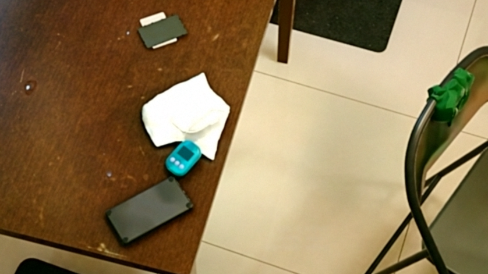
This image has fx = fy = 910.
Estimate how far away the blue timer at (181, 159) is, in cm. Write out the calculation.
Actual size ≈ 7.4 cm
Edge pixels: (171, 172), (195, 144)
Apparent size = √((195 - 171)² + (172 - 144)²) = 37 px
Depth = focal length · actual size / apparent size = 910 · 7.4 / 37 = 182.0 cm
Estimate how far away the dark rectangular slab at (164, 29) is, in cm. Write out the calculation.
Actual size ≈ 9.6 cm
Edge pixels: (142, 38), (182, 23)
Apparent size = √((182 - 142)² + (38 - 23)²) = 43 px
Depth = focal length · actual size / apparent size = 910 · 9.6 / 43 = 203.2 cm
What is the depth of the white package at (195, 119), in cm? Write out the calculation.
Actual size ≈ 16.2 cm
Edge pixels: (160, 145), (222, 100)
Apparent size = √((222 - 160)² + (145 - 100)²) = 77 px
Depth = focal length · actual size / apparent size = 910 · 16.2 / 77 = 191.5 cm
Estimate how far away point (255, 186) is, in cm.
264.2
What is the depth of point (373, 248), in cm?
252.2
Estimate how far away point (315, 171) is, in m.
2.66
